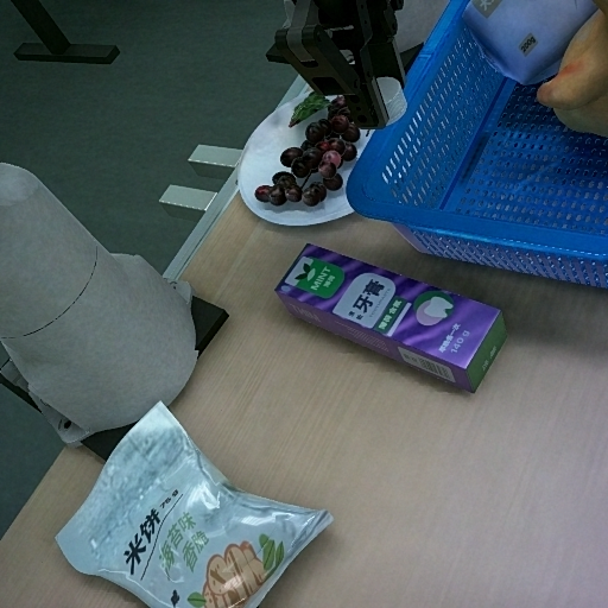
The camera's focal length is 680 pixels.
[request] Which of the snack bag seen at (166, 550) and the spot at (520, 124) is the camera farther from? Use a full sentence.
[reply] Measured from the camera, the farther of the snack bag seen at (166, 550) and the spot at (520, 124) is the spot at (520, 124).
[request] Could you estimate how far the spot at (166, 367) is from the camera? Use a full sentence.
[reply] The distance from the camera to the spot at (166, 367) is 23.4 in.
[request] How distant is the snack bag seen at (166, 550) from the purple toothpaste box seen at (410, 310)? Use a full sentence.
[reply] The distance separating the purple toothpaste box seen at (410, 310) and the snack bag seen at (166, 550) is roughly 10.0 in.
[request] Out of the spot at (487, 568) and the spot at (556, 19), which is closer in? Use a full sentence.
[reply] Of the spot at (487, 568) and the spot at (556, 19), the shallower in depth is the spot at (487, 568).
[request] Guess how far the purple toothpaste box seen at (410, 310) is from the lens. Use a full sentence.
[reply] From where the picture was taken, the purple toothpaste box seen at (410, 310) is about 20.8 in away.
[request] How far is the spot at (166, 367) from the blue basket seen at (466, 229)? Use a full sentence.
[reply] The Euclidean distance from the spot at (166, 367) to the blue basket seen at (466, 229) measures 11.2 in.
